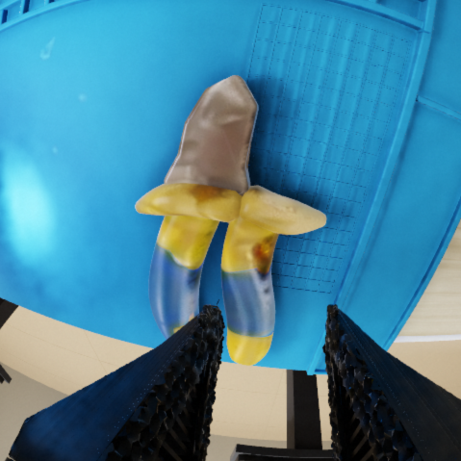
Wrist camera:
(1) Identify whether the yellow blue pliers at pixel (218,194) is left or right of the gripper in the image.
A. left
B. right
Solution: A
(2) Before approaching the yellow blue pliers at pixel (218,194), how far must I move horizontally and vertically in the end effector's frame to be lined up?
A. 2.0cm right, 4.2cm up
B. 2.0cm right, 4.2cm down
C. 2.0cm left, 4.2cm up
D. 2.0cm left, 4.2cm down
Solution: C
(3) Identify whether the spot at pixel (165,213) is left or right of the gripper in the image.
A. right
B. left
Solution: B
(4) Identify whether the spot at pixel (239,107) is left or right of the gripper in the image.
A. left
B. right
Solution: A
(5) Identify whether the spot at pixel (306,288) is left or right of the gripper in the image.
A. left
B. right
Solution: B
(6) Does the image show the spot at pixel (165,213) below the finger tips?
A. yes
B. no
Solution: B
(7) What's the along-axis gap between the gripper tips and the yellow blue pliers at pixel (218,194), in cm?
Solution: 1.9cm
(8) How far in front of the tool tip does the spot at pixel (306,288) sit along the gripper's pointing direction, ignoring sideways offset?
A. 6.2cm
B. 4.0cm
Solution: B
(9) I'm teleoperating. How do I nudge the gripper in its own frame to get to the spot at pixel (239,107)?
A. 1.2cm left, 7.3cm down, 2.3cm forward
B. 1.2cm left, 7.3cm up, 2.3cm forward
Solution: B
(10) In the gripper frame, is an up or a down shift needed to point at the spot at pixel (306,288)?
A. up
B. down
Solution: B
